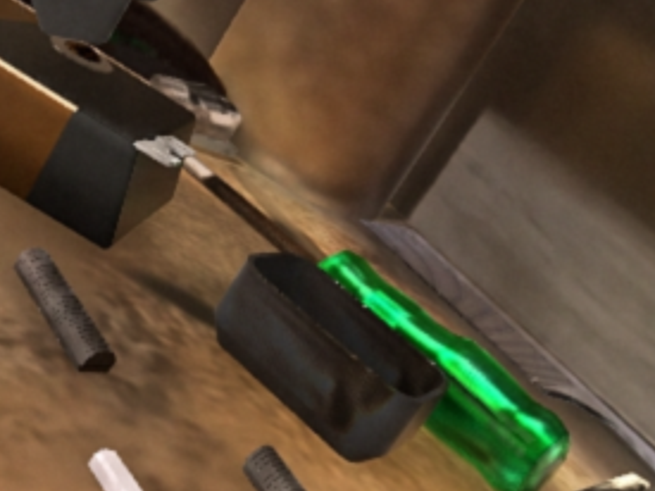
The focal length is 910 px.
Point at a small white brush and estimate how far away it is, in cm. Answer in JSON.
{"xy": [122, 489], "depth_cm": 15.7}
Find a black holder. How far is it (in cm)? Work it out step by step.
Pixel: (365, 375)
Edge pixels: (233, 279), (415, 433)
Span in pixels = √((415 − 233)² + (433 − 279)²) = 238 px
Real span ≈ 5.8 cm
Distance = focal length × real span / span in pixels = 910 × 5.8 / 238 = 22.2 cm
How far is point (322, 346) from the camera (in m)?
0.215
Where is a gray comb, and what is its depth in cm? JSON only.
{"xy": [498, 330], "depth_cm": 38.0}
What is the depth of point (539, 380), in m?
0.352
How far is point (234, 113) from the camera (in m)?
0.356
